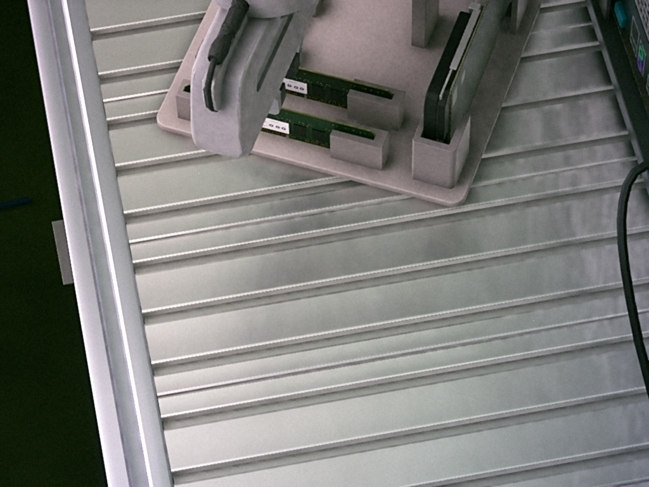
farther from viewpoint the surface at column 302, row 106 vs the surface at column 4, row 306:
surface at column 4, row 306
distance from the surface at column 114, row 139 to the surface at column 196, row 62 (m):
0.20
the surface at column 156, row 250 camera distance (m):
1.66
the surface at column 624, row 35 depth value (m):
1.72
